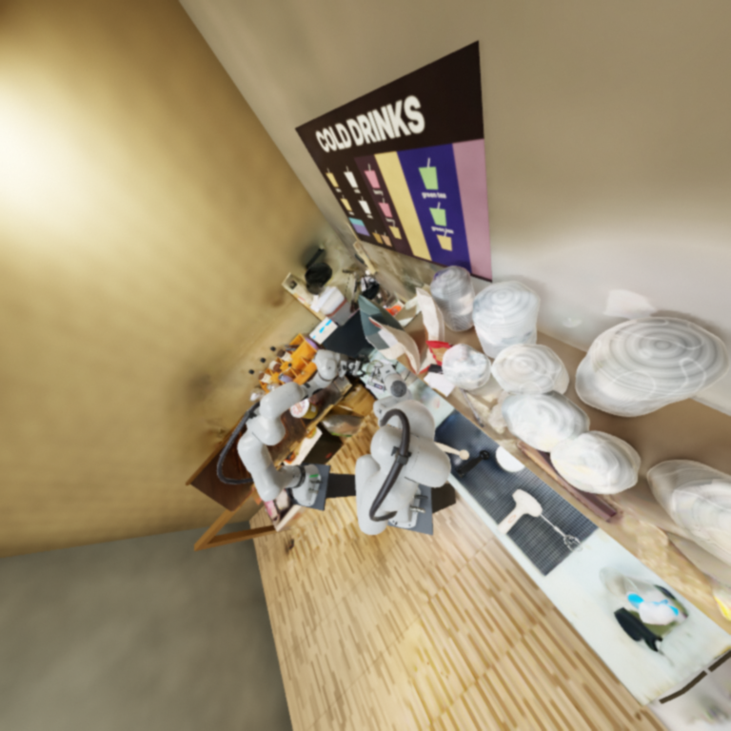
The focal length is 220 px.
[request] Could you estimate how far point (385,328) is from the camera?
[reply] The depth is 658mm.
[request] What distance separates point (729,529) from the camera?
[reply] About 300mm from the camera.
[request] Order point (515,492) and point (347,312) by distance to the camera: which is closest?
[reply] Should be point (515,492).
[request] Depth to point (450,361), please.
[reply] About 558mm from the camera.
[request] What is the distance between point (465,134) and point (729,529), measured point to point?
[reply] About 733mm, straight-line.
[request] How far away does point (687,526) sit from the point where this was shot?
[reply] Approximately 321mm.
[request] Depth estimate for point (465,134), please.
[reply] 398mm from the camera.
